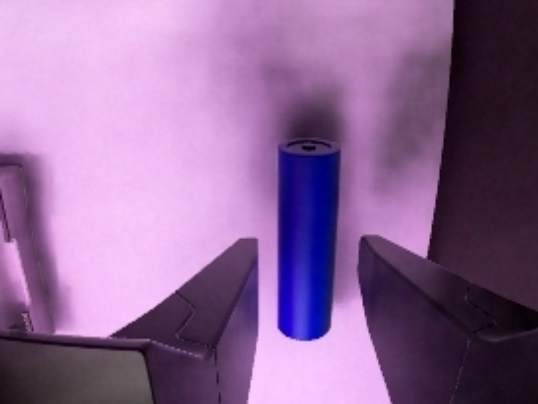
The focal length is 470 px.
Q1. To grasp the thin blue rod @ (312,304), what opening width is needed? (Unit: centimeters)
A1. 1.4cm.

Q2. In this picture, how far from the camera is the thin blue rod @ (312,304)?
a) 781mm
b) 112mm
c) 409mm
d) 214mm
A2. b) 112mm

